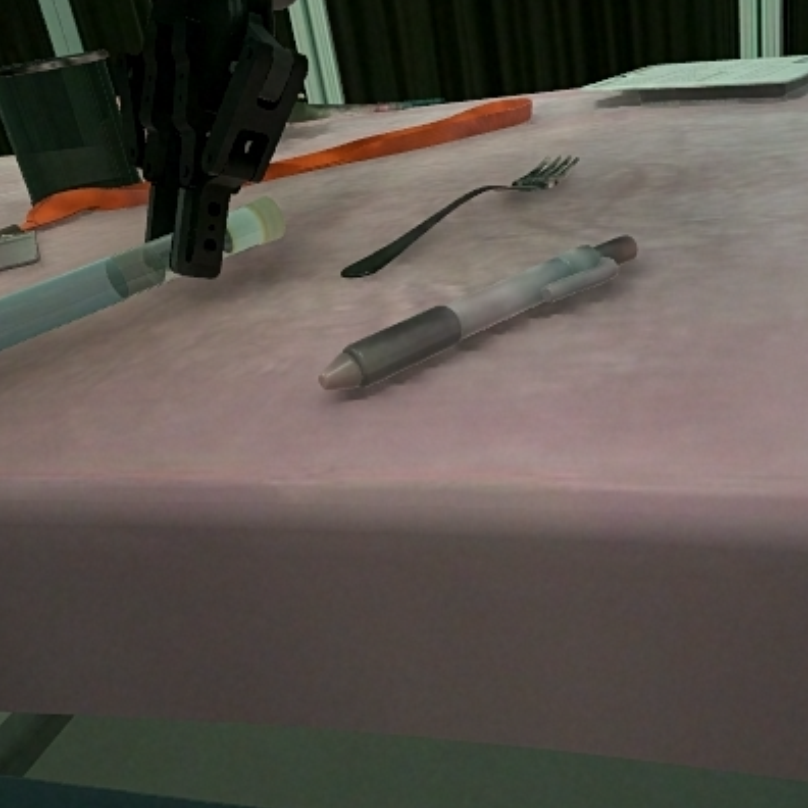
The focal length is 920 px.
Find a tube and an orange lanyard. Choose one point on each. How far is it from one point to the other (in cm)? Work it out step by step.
Tube: at (135, 278), depth ≈ 40.1 cm
Orange lanyard: at (52, 209), depth ≈ 65.1 cm
Offset in the image plane ≈ 17.2 cm
Depth offset = 65.1 − 40.1 = 25.0 cm
Total distance = √(offset in the image plane² + depth offset²) = √(17.2² + 25.0²) = 30.3 cm
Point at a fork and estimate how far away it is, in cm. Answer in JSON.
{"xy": [380, 258], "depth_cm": 43.1}
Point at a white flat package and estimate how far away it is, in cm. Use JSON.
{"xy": [760, 72], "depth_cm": 68.3}
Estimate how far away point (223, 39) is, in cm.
38.0
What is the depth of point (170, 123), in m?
0.42
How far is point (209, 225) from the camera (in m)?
0.41
